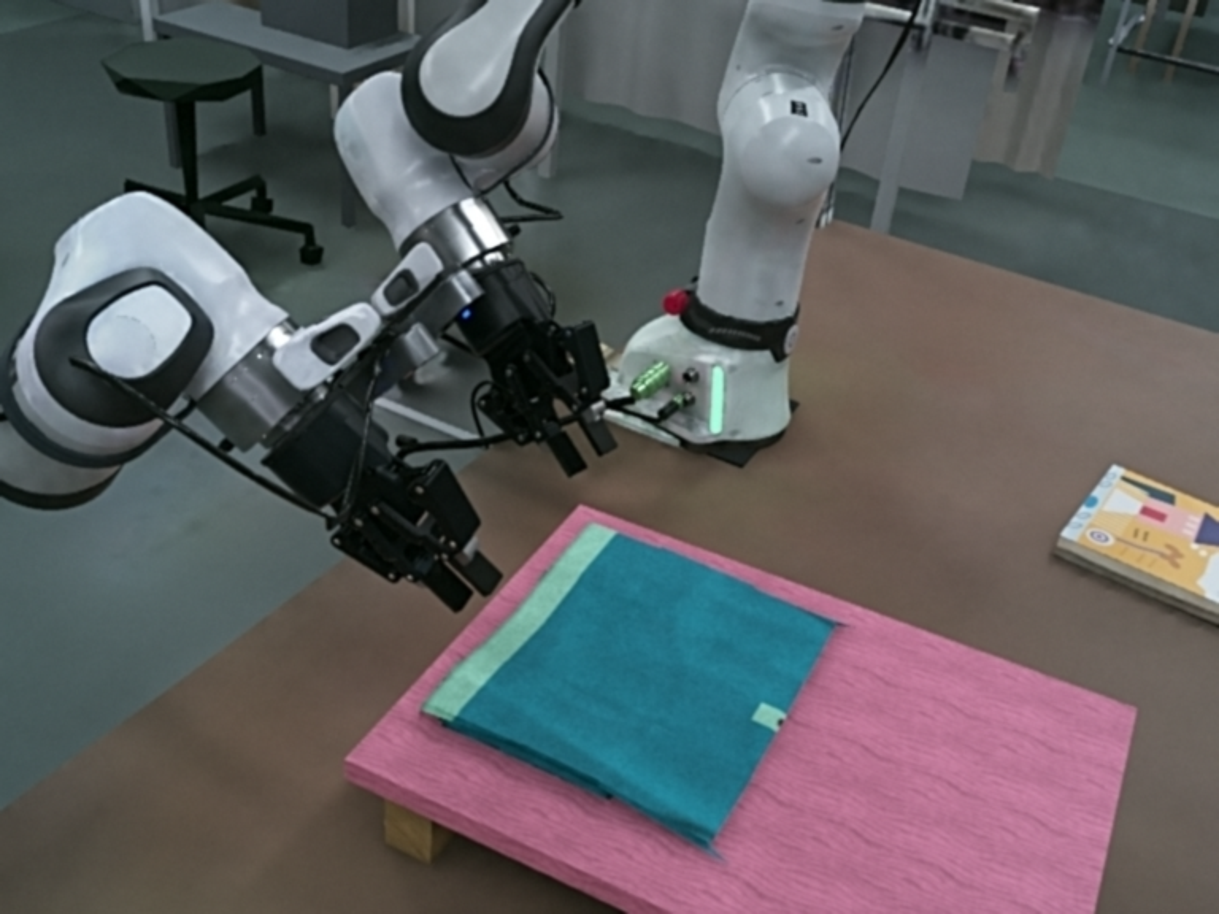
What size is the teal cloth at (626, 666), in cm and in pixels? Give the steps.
Actual size ≈ 22.9 cm
Edge pixels: (513, 612), (774, 737)
Size in pixels = √((774 - 513)² + (737 - 612)²) = 289 px
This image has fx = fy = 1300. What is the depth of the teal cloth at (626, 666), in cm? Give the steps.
Distance from the camera = focal length × actual size / size in pixels = 1300 × 22.9 / 289 = 103.0 cm
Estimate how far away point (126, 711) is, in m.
2.020
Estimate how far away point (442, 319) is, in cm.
101.0
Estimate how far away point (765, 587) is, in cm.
111.1
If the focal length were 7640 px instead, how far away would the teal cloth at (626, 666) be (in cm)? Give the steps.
Distance from the camera = focal length × actual size / size in pixels = 7640 × 22.9 / 289 = 605.4 cm
